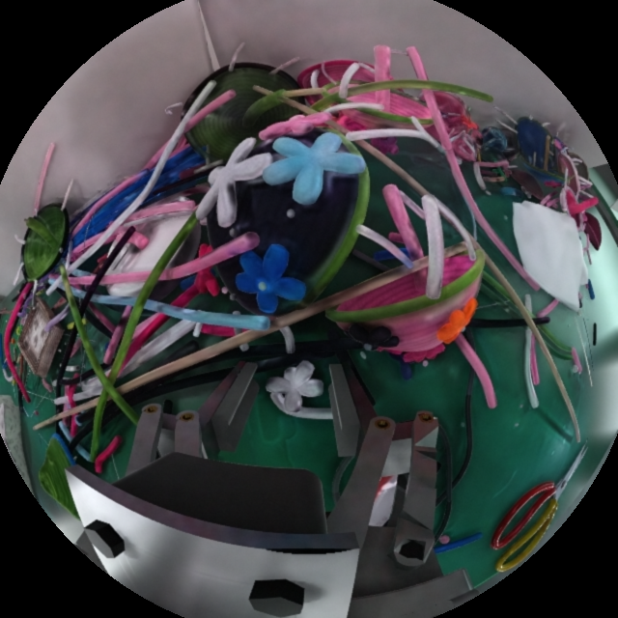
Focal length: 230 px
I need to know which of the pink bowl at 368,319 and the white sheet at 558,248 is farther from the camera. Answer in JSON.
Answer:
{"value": "white sheet"}
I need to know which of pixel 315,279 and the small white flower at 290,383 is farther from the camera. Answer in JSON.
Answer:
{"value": "small white flower at 290,383"}
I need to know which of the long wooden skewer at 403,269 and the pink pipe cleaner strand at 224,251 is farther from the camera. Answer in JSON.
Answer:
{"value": "long wooden skewer"}
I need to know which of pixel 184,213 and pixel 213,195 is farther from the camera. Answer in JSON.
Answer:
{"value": "pixel 184,213"}
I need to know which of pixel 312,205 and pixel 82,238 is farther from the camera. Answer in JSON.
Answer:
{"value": "pixel 82,238"}
